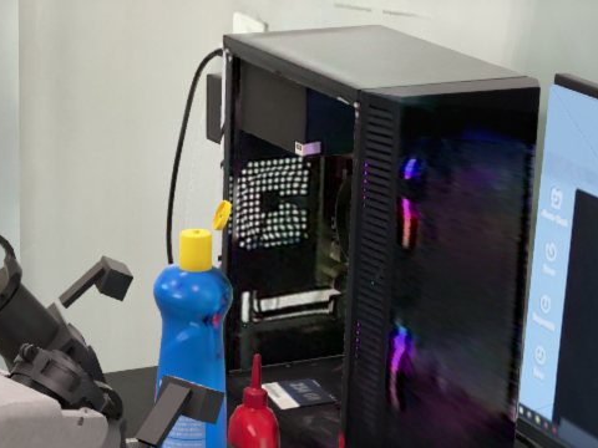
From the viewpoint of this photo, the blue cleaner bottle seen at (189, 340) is 1.68 m away.
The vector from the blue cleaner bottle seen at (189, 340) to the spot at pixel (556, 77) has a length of 0.37 m.
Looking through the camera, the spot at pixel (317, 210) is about 2.03 m away.
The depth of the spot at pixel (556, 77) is 1.62 m.
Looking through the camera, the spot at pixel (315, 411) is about 1.93 m away.
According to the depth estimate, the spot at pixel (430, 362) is 1.77 m from the camera.
